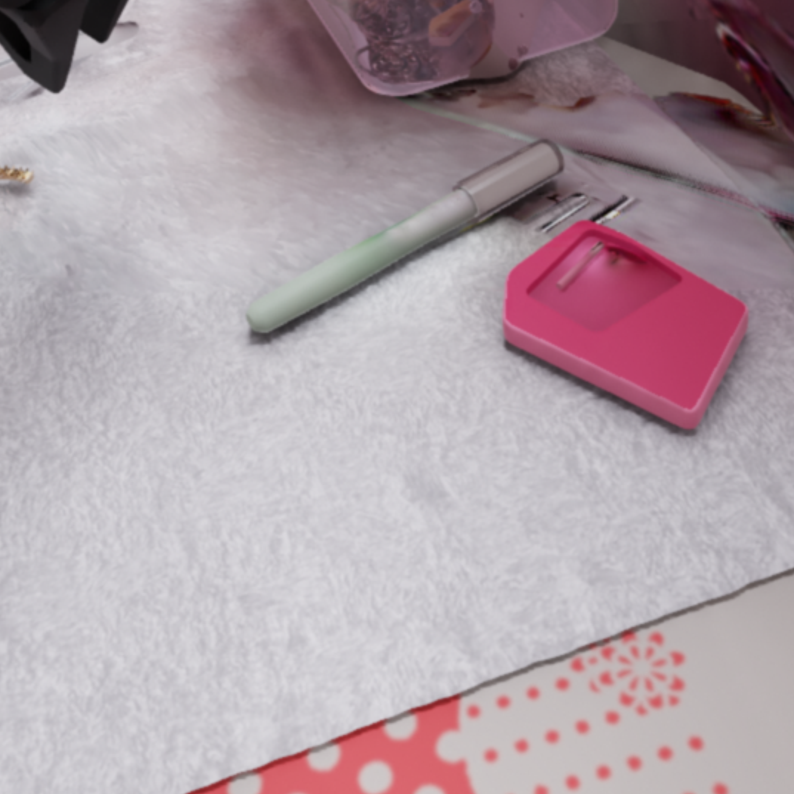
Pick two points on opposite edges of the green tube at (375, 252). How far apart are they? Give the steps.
Physical size ≈ 8.3 cm
Opposite edges: (249, 323), (474, 198)
Apparent size = sqrt((474 - 249)^2 + (323 - 198)^2) = 257 px
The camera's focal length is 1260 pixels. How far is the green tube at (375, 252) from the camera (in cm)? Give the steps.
Distance from the camera = focal length * physical size / apparent size = 1260 * 8.3 / 257 = 40.7 cm
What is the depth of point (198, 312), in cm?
39.2
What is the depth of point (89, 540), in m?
0.330
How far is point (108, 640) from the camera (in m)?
0.306
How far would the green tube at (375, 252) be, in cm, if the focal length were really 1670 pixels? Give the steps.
Distance from the camera = focal length * physical size / apparent size = 1670 * 8.3 / 257 = 53.9 cm
